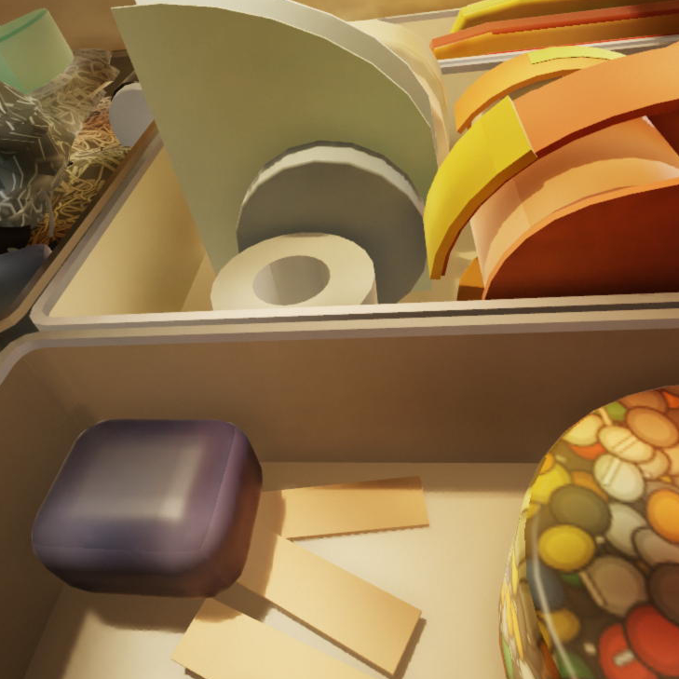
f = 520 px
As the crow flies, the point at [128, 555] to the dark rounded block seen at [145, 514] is 0.009m.
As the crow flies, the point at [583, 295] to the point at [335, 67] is 0.087m.
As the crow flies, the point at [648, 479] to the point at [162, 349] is 0.103m.
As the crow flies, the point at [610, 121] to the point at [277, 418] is 0.100m.
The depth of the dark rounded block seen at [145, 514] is 0.109m.
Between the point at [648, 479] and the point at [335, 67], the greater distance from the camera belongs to the point at [335, 67].
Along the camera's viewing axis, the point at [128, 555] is 0.108m out.
